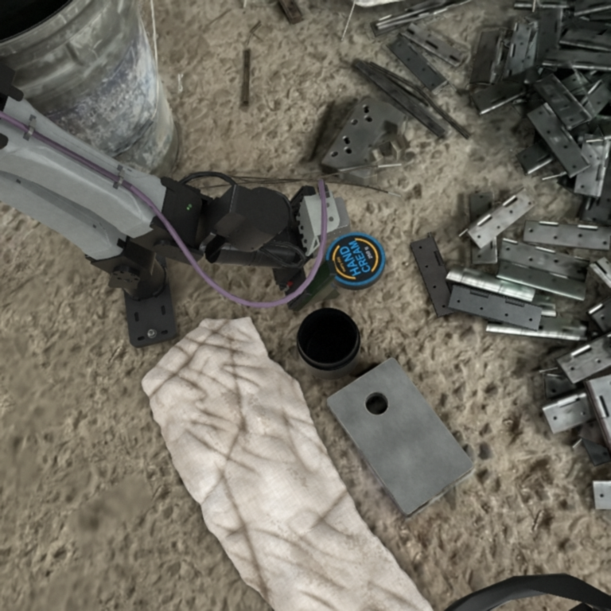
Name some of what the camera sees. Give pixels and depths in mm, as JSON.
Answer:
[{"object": "drilled metal bracket", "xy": [375, 117], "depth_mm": 924}, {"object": "loose hinge", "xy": [527, 259], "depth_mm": 825}, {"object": "dark steel hinge", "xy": [433, 267], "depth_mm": 831}, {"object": "white cloth", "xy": [219, 378], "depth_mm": 780}, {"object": "grey metal block", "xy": [398, 438], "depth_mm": 733}]

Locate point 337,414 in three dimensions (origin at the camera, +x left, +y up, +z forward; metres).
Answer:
(-0.042, -0.142, 0.752)

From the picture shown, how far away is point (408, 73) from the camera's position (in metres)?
0.980

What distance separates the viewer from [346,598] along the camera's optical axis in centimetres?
66.2

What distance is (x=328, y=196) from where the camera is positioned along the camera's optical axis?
0.694m

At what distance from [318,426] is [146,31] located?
2.652ft

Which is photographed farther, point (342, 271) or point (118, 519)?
point (342, 271)

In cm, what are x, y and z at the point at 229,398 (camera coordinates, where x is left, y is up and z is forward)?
(10.2, -12.5, 76.9)

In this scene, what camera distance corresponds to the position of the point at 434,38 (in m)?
0.998

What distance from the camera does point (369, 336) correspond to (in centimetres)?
80.9

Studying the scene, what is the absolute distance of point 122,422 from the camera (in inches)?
31.38

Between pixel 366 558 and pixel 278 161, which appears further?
pixel 278 161

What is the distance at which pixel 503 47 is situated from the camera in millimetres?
976

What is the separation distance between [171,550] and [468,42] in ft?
3.043

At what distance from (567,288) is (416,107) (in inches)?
14.97

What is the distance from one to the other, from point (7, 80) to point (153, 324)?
0.389m

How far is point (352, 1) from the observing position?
39.65 inches

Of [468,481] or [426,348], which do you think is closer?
[468,481]
